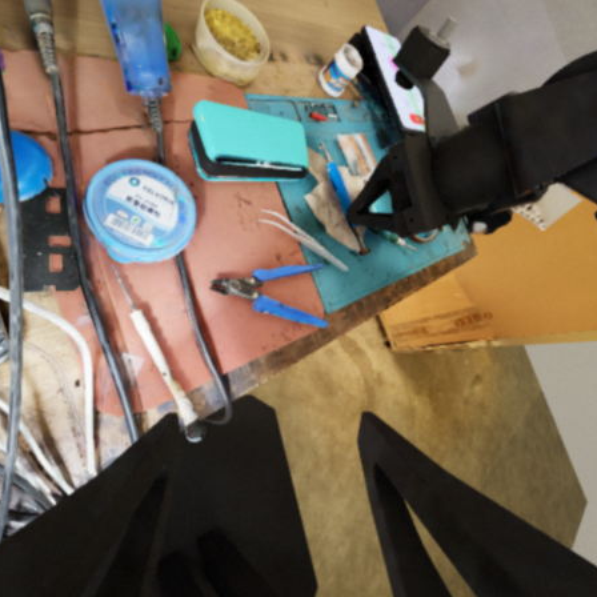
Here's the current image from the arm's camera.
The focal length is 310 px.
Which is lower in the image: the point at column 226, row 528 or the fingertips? the point at column 226, row 528
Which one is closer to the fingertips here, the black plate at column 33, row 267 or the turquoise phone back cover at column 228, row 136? the black plate
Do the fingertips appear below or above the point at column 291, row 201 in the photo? below
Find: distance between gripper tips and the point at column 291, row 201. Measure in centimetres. ~25.0 cm
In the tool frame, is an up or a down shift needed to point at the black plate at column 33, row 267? up
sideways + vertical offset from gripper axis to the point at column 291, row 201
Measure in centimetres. right: 2.6 cm, up: 4.1 cm
